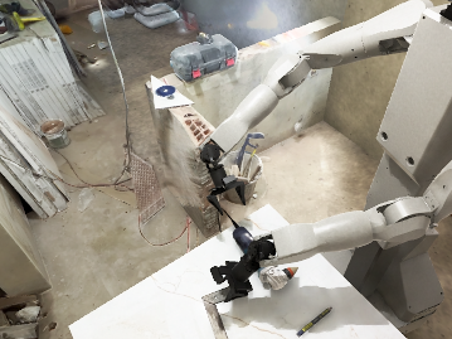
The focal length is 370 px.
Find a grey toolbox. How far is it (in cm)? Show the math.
Location: (189, 57)
Opposite edges: (172, 66), (232, 43)
Apparent span = √((232 - 172)² + (66 - 43)²) = 64 px
True span ≈ 36.7 cm
Depth = focal length × true span / apparent span = 370 × 36.7 / 64 = 212.2 cm
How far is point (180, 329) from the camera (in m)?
1.158
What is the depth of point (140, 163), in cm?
290.0
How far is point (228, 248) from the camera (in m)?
1.350
